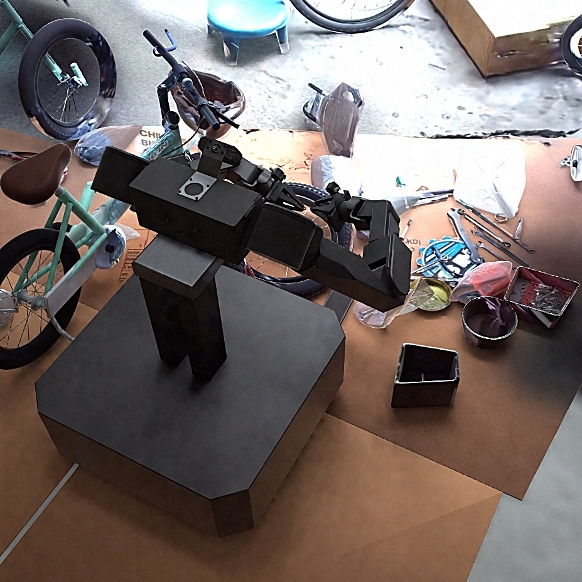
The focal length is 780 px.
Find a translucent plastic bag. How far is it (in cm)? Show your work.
Position in the image: (501, 191)
Edge pixels: (457, 173), (525, 185)
Apparent span = sqrt((525 - 457)^2 + (185 - 173)^2) = 69 px
True span ≈ 24.1 cm
Distance = focal length * true span / apparent span = 780 * 24.1 / 69 = 272.4 cm
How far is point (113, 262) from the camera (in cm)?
236.7
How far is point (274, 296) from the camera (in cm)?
207.8
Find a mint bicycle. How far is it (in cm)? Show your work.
Position in the image: (29, 105)
Edge pixels: (58, 19), (58, 140)
Apparent span = 140 - 19 = 121 px
True span ≈ 39.8 cm
Distance = focal length * true span / apparent span = 780 * 39.8 / 121 = 256.6 cm
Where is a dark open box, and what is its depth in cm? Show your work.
Position in the image: (404, 395)
Edge pixels: (395, 374), (458, 384)
Apparent span = sqrt((458 - 395)^2 + (384 - 374)^2) = 64 px
True span ≈ 16.8 cm
Distance = focal length * true span / apparent span = 780 * 16.8 / 64 = 204.8 cm
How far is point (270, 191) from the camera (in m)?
2.17
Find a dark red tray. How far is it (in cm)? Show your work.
Position in the image: (531, 274)
Edge pixels: (508, 288), (566, 306)
Apparent span = sqrt((566 - 508)^2 + (306 - 288)^2) = 61 px
True span ≈ 17.7 cm
Distance = focal length * true span / apparent span = 780 * 17.7 / 61 = 226.3 cm
